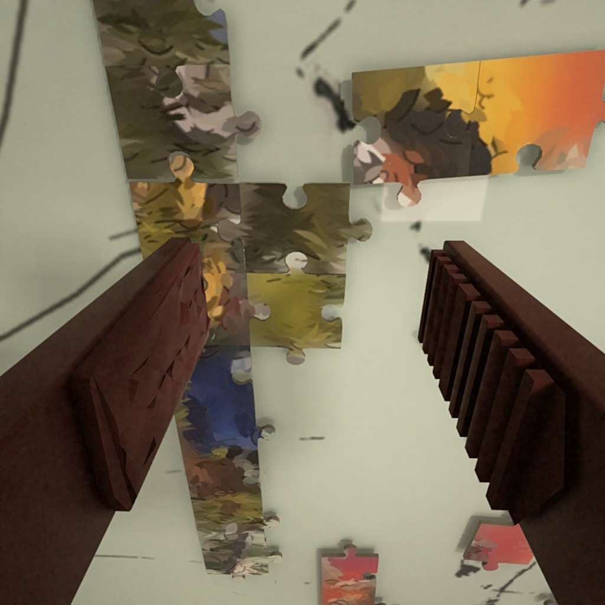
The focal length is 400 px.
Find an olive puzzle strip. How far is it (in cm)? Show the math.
Position in the image: (130, 26)
Edge pixels: (102, 49), (229, 49)
Size in pixels = 229 − 102 = 127 px
Actual size ≈ 3.2 cm
Depth = focal length × actual size / size in pixels = 400 × 3.2 / 127 = 10.1 cm
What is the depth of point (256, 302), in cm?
13.0
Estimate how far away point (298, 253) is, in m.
0.122
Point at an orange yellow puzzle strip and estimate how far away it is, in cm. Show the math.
Position in the image: (419, 120)
Edge pixels: (474, 61), (484, 175)
Size in pixels = √((484 − 474)² + (175 − 61)²) = 114 px
Actual size ≈ 2.8 cm
Depth = focal length × actual size / size in pixels = 400 × 2.8 / 114 = 9.8 cm
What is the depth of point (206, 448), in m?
0.161
